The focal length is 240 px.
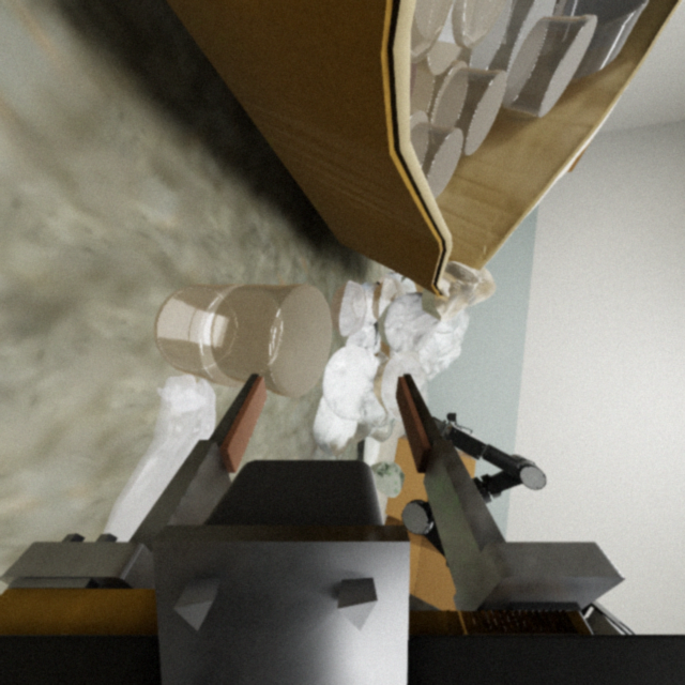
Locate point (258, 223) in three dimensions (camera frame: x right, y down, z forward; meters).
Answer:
(-0.104, -0.147, 0.290)

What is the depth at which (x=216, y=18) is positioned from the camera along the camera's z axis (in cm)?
13.6

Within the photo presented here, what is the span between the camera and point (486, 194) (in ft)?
1.27

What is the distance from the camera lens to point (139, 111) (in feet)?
0.57

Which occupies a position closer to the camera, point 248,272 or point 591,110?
point 248,272

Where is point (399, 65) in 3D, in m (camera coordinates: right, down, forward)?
(0.020, -0.099, 0.084)

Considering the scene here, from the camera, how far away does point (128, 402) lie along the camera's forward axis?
191mm

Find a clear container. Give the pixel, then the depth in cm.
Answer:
(186, 341), 18.2 cm

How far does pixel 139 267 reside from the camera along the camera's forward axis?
7.30 inches

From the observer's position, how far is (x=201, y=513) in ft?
0.25

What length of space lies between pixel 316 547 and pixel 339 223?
14.59 inches

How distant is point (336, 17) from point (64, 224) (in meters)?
0.19

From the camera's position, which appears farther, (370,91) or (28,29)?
(28,29)

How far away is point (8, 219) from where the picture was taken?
0.13 metres

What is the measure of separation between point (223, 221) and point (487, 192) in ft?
1.34

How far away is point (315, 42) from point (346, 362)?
1.370 ft

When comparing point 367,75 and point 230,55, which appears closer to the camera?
point 367,75

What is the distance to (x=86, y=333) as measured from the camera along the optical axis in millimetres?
163
